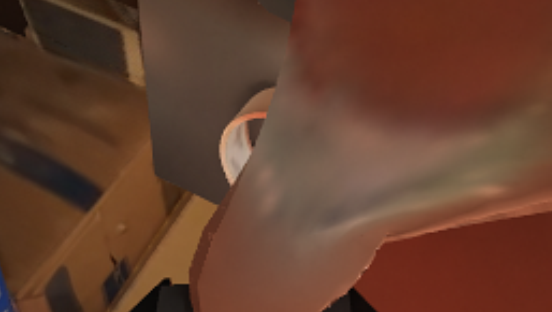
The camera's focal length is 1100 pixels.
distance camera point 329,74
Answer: approx. 13.8 centimetres
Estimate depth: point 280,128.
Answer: approx. 13.2 centimetres
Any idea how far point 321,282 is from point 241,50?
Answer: approx. 46.2 centimetres
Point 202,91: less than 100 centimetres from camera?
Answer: yes
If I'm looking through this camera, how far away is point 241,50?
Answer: approx. 57.0 centimetres
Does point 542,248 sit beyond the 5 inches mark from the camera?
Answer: yes
